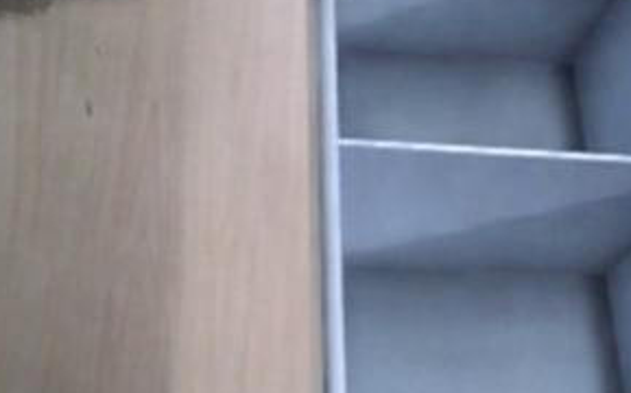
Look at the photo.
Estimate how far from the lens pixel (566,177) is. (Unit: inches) 6.1 inches
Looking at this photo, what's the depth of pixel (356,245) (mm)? 179 millimetres
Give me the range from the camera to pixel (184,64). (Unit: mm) 463 millimetres
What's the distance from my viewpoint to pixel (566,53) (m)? 0.221 metres
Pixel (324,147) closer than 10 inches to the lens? yep
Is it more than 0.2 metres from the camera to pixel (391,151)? nope
